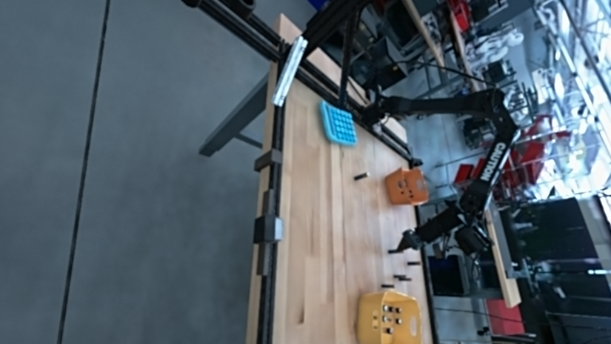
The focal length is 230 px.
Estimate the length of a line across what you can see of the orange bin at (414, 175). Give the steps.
Physical span ≈ 13.7 cm
Edges: (401, 166), (410, 204)
Span in the image = sqrt((410 - 401)^2 + (204 - 166)^2) = 39 px
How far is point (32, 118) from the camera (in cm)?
81.9
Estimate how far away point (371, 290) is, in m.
0.64
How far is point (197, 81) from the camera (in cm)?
130.2
